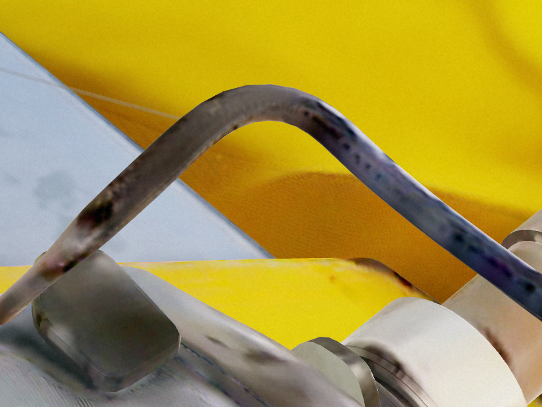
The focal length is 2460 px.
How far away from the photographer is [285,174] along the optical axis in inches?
27.14

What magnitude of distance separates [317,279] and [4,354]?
0.287 meters

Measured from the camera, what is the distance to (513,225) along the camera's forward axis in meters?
0.654

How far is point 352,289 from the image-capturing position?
51.4 centimetres

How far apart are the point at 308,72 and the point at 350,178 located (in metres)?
0.039

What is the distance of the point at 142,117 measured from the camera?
70.8 centimetres

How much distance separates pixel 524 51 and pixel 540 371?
1.310 ft

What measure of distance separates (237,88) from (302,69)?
1.542 ft

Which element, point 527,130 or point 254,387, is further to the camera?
point 527,130

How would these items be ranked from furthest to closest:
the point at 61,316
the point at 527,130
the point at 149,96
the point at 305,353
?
the point at 149,96 → the point at 527,130 → the point at 305,353 → the point at 61,316

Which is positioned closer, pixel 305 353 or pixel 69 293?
pixel 69 293

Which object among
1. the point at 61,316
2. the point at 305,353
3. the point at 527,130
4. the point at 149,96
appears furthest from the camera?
the point at 149,96

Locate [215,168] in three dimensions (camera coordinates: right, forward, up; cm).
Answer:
(-1.6, 70.3, 1.0)

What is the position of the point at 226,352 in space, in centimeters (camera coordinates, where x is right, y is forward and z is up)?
(-0.4, 24.2, -1.5)

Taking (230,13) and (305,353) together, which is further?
(230,13)

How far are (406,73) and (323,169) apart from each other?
0.036 meters

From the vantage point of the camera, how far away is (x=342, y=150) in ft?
0.745

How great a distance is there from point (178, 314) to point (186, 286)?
0.845ft

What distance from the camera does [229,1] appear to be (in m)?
0.720

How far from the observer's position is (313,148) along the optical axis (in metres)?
0.687

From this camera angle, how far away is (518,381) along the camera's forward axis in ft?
0.896

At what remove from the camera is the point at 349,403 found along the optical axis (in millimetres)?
244

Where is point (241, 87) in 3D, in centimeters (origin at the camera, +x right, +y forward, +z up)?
(-0.3, 23.2, 1.1)
